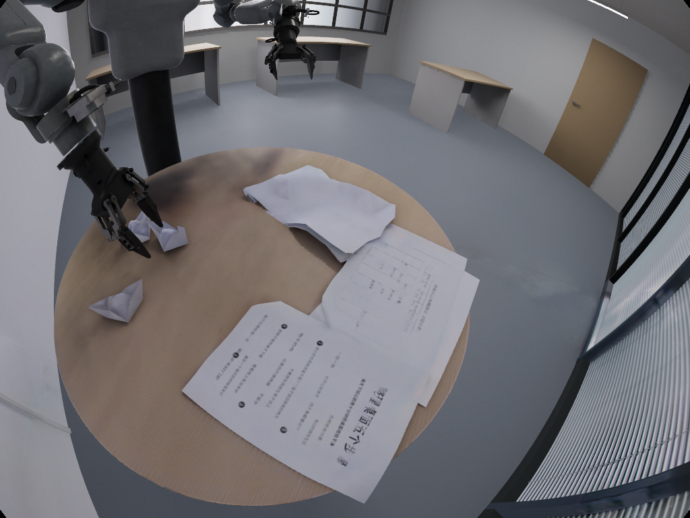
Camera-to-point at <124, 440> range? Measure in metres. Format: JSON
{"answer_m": 0.260}
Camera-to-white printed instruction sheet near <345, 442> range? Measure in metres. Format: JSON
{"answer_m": 0.323}
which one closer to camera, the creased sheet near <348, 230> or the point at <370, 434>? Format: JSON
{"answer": "point at <370, 434>"}
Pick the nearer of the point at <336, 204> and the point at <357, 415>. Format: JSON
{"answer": "point at <357, 415>"}
